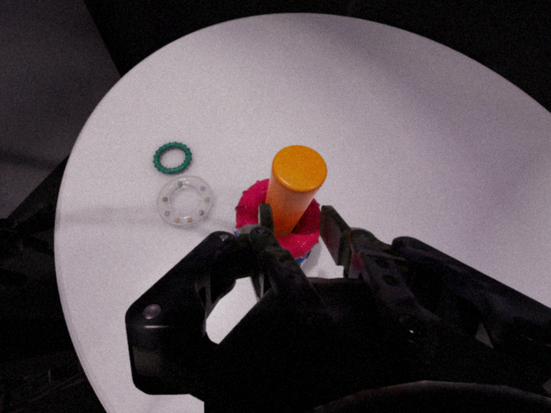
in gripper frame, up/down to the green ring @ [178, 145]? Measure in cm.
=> 0.8 cm up
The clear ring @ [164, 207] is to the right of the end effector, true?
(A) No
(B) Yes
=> A
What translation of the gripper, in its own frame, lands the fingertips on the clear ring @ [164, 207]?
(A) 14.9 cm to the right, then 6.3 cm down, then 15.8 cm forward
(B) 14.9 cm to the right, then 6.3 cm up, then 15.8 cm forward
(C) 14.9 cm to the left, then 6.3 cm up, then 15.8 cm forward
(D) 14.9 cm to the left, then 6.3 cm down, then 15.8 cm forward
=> D
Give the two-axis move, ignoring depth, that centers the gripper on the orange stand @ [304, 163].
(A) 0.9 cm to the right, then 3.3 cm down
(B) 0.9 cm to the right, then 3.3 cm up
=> B
